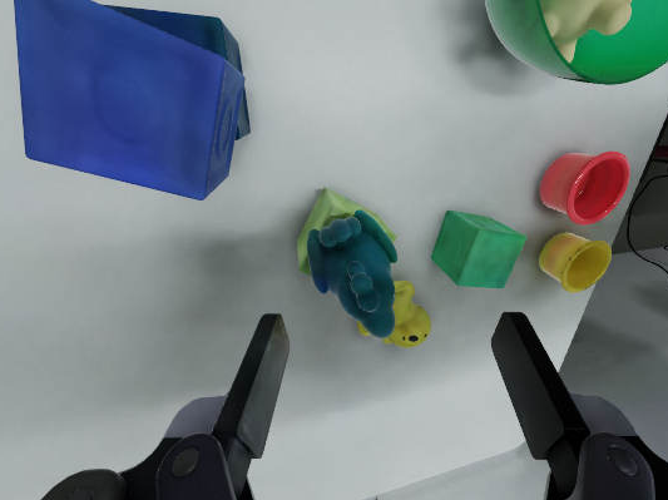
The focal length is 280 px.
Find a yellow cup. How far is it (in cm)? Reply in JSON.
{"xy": [584, 265], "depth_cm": 33.2}
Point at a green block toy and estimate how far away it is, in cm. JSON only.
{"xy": [495, 251], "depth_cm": 24.1}
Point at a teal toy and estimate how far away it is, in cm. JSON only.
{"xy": [367, 283], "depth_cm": 13.7}
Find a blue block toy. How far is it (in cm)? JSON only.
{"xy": [133, 115], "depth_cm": 9.7}
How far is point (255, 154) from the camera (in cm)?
20.8
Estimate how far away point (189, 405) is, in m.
0.073
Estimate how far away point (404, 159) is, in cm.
24.0
